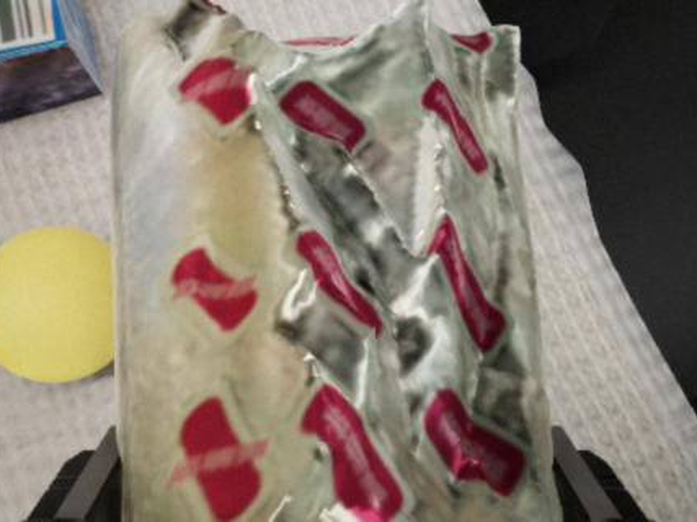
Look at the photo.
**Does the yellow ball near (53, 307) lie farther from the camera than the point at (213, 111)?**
Yes.

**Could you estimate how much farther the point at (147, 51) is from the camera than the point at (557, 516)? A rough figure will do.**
Approx. 3 cm.

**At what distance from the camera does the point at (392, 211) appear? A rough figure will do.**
Approx. 15 cm.

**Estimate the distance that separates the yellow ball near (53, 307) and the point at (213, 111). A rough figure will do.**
Approx. 16 cm.

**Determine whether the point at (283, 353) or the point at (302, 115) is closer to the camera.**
The point at (283, 353).

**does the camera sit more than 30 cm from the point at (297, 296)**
No.

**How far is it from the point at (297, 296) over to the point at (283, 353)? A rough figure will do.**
Approx. 1 cm.

